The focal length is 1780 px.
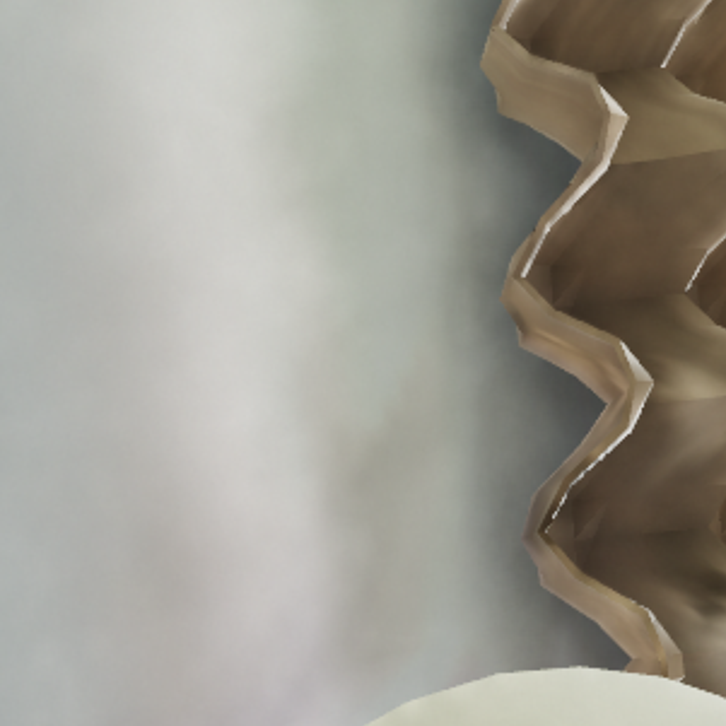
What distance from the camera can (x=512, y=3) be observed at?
0.348 metres

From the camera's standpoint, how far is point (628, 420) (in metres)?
0.317

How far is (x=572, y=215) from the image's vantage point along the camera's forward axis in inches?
14.34

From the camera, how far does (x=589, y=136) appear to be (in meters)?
0.344

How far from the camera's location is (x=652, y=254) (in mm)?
368
